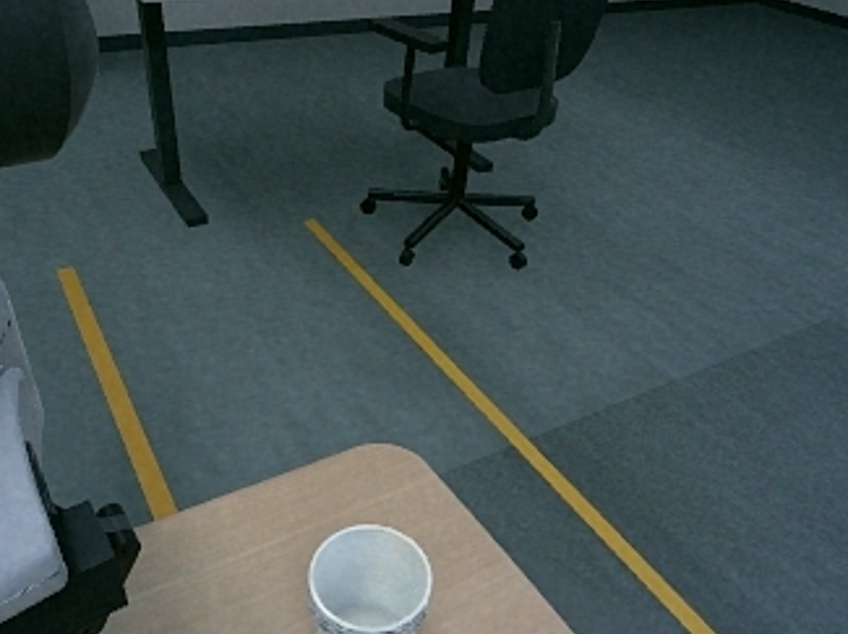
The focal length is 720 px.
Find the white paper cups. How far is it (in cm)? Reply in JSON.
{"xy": [356, 590], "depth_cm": 48.8}
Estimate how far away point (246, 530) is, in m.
0.570
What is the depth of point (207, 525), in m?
0.571
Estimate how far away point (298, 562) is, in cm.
55.0
